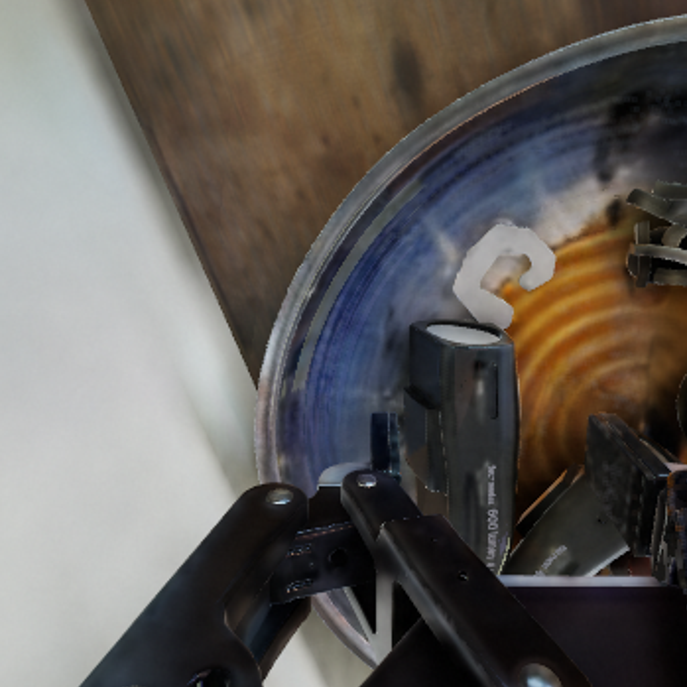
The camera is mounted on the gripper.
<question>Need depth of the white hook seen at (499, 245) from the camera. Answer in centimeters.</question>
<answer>The camera is 19.6 cm from the white hook seen at (499, 245).</answer>
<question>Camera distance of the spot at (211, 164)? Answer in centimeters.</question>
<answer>Somewhere near 22.7 cm.</answer>
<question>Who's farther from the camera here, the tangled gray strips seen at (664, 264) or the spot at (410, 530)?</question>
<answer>The tangled gray strips seen at (664, 264) lies farther out.</answer>
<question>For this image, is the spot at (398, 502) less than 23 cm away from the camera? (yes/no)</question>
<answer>Yes</answer>
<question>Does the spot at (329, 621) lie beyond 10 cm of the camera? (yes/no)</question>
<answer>Yes</answer>
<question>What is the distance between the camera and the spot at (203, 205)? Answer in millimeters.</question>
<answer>Its depth is about 233 mm.</answer>
